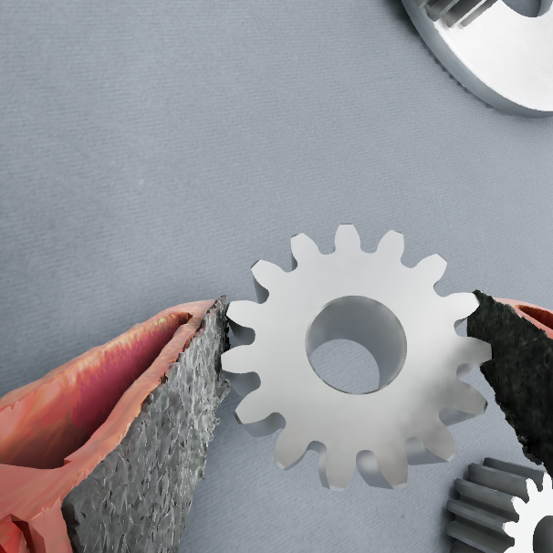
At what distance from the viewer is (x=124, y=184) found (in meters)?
0.136

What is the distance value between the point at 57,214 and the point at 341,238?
85 mm

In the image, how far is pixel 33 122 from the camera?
13.0 cm

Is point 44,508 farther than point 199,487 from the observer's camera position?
No

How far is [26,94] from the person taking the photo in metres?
0.130

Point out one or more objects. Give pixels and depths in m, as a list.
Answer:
- silver planetary gear (303, 407): 0.069 m

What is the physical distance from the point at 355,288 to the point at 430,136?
0.132 meters

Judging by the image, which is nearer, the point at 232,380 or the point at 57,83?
the point at 232,380

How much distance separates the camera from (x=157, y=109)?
5.64 inches

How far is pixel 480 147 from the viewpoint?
0.195m

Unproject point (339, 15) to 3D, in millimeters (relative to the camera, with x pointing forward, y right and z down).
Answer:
(175, 23, -96)

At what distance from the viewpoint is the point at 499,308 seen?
7.2 cm

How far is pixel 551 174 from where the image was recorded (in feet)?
0.692

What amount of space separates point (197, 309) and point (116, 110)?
0.278 ft

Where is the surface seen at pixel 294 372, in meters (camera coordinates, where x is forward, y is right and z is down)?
(0.071, 0.003, 0.014)

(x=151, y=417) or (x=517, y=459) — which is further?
(x=517, y=459)

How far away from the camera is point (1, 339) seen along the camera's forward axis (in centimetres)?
11.9

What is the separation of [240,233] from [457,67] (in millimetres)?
117
